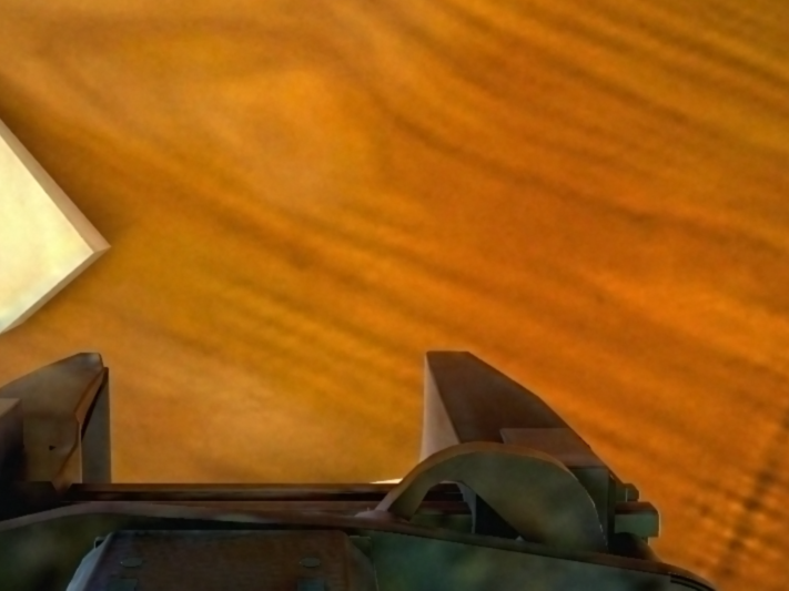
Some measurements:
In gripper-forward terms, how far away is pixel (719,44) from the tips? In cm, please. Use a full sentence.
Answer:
Counting only the direction the gripper points, pixel (719,44) is ahead of the jaw tips by 7.6cm.
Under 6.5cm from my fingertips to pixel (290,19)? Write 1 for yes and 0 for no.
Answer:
0
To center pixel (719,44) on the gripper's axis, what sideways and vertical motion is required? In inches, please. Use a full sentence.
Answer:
The alignment correction needed for pixel (719,44) in the gripper's frame is 4.2in to the right and 2.9in up.
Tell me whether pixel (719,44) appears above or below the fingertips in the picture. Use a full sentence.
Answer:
Pixel (719,44) appears above the fingertips in the picture.
